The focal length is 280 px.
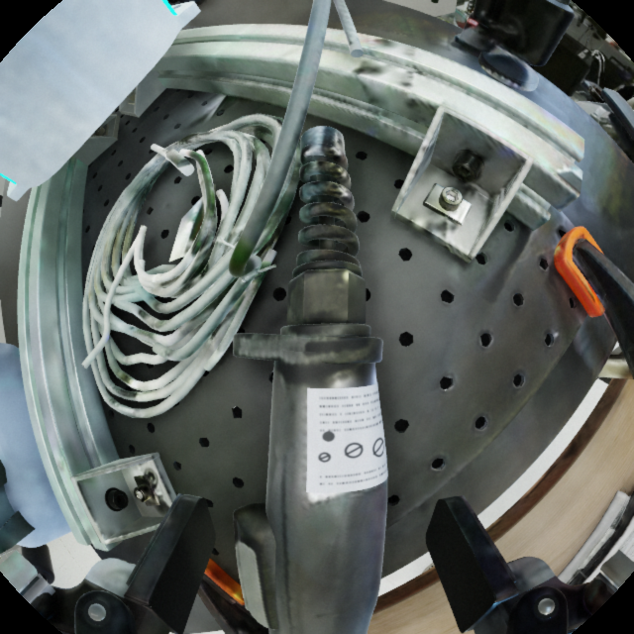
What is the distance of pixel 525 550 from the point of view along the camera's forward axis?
9.5 cm

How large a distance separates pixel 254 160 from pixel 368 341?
114mm

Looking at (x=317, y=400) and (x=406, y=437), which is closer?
(x=317, y=400)

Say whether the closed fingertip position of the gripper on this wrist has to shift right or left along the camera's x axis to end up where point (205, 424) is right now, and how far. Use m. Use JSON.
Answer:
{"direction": "left", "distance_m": 0.054}

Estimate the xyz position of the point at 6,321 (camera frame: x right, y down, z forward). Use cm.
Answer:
(-38.9, 0.6, 19.4)

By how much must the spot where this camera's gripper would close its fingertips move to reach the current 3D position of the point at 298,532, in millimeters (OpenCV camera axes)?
(-7, 10, 1)

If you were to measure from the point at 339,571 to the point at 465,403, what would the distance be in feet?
0.266

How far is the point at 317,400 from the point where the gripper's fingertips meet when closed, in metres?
0.036

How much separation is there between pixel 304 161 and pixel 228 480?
0.148 meters

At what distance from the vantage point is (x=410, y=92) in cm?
7.8

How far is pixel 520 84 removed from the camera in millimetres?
117

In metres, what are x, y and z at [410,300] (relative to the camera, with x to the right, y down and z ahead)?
(0.038, -0.007, 0.110)

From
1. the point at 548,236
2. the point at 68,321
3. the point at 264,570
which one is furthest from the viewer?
the point at 68,321

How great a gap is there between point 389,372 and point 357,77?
0.123m

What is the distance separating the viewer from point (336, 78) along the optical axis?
0.294ft

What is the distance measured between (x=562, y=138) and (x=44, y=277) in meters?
0.275

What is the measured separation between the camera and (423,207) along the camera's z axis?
10.6cm

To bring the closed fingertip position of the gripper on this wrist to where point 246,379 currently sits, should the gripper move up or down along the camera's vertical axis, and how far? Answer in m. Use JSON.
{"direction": "up", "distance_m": 0.031}

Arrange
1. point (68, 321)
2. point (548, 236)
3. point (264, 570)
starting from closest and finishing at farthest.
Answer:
point (264, 570) → point (548, 236) → point (68, 321)

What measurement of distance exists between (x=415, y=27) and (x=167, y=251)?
285 mm

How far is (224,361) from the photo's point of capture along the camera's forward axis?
0.121 meters

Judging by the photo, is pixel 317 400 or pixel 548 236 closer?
pixel 317 400

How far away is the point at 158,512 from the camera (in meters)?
0.111

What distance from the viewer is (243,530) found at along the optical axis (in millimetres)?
76

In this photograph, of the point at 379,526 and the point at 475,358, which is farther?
the point at 475,358

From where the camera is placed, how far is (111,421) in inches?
5.11

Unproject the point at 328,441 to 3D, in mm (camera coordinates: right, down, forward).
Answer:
(3, 36, 76)
